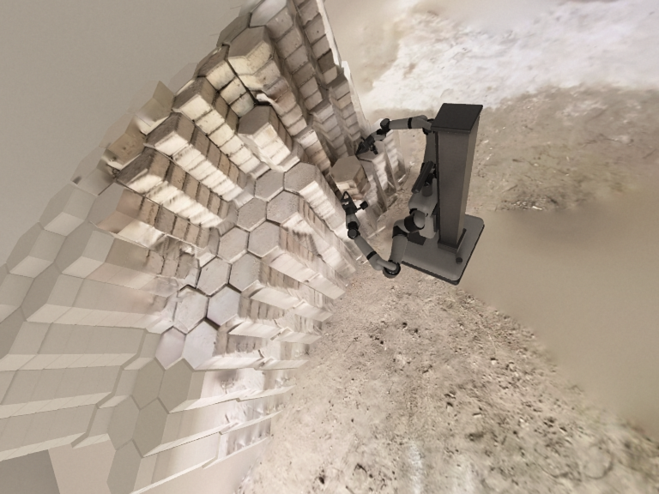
Query: How far is the hexagonal block located at (350, 175) from me, looking through this camera?
1: 153.2 cm 2: 267.7 cm
Result: 1
Query: Distance of the spot at pixel (166, 380) from the lens?
1: 76.0 cm 2: 120.6 cm 3: 191.2 cm 4: 47.9 cm
Result: 2
Query: Tell me the distance from the viewpoint to the spot at pixel (160, 424).
1: 196.2 cm 2: 112.4 cm
Result: 2
Query: Tell me the distance from the viewpoint to the spot at pixel (452, 281).
1: 166.1 cm 2: 239.3 cm 3: 115.2 cm 4: 344.9 cm
Result: 1
Query: Estimate how far from the lens the spot at pixel (453, 113) is.
1: 82.0 cm 2: 37.8 cm 3: 17.4 cm 4: 8.0 cm
Result: 1
Query: camera to the spot at pixel (136, 134) distance pls
1: 109.1 cm 2: 198.0 cm
Result: 1
